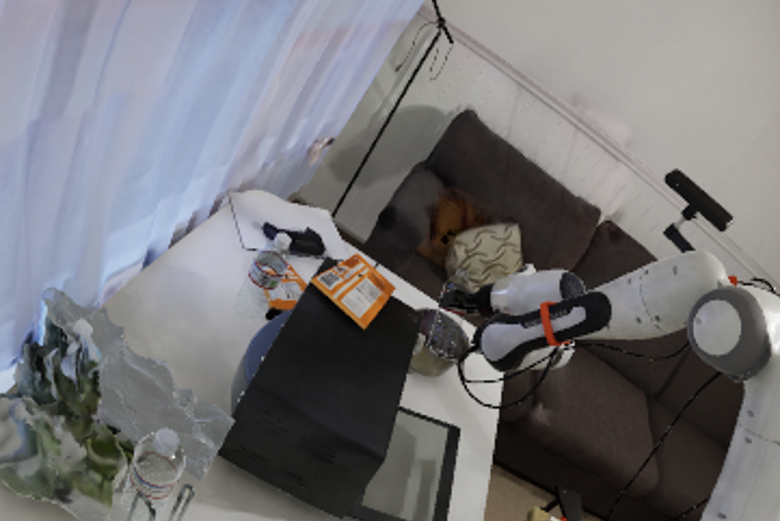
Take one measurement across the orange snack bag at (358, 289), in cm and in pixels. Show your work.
True span ≈ 10.8 cm
Edges: (333, 266), (380, 309)
Span in the image = √((380 - 333)² + (309 - 266)²) = 64 px
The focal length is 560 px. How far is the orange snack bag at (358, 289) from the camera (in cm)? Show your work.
Distance = focal length · true span / span in the image = 560 · 10.8 / 64 = 94.5 cm
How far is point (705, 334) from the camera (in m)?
0.632
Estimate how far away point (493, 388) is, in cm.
132.7
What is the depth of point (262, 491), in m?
0.781
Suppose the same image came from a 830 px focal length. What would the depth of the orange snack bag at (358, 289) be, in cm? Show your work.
Distance = focal length · true span / span in the image = 830 · 10.8 / 64 = 140.1 cm
